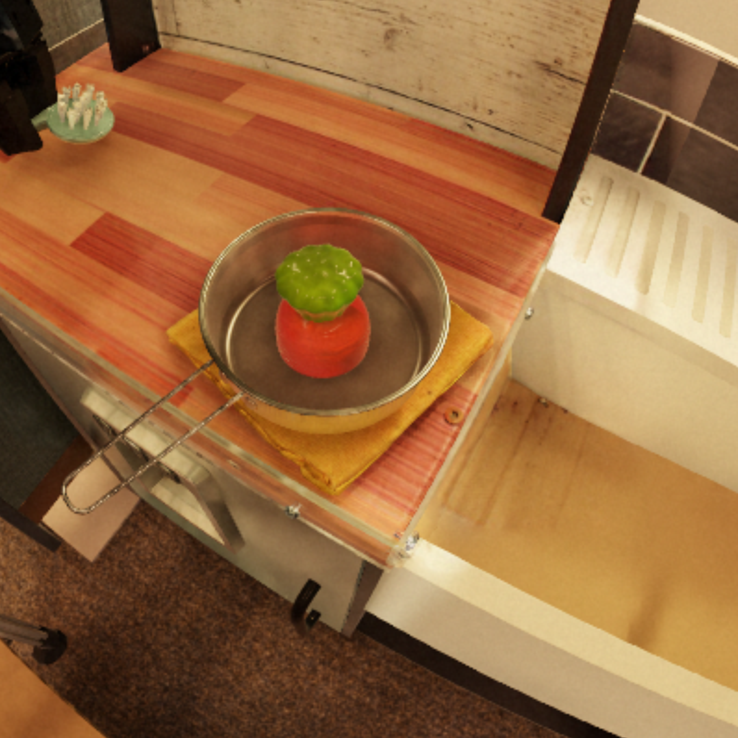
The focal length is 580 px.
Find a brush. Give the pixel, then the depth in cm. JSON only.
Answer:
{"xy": [67, 114], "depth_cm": 26.1}

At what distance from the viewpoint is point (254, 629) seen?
651 millimetres

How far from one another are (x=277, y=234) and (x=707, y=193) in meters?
0.27

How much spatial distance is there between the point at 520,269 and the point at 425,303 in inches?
2.71

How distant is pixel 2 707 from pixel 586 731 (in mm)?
646

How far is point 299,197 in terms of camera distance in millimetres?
295

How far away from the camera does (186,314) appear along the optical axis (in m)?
0.25

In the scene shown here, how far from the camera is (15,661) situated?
44.8cm

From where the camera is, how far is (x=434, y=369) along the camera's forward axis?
232 mm

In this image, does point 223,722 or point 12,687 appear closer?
point 12,687

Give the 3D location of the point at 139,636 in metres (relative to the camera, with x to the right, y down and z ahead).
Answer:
(-0.275, 0.341, 0.629)

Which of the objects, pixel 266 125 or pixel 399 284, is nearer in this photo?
pixel 399 284

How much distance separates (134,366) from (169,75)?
0.25 metres

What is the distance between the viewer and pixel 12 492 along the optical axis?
0.56 m

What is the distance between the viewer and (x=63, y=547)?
67.6 cm

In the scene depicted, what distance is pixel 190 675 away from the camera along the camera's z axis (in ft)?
2.00

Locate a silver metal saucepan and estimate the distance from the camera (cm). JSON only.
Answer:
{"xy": [240, 290], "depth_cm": 24.1}

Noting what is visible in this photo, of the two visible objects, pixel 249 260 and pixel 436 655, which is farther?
pixel 436 655

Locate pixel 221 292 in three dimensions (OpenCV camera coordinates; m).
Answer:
(-0.059, -0.031, 0.226)
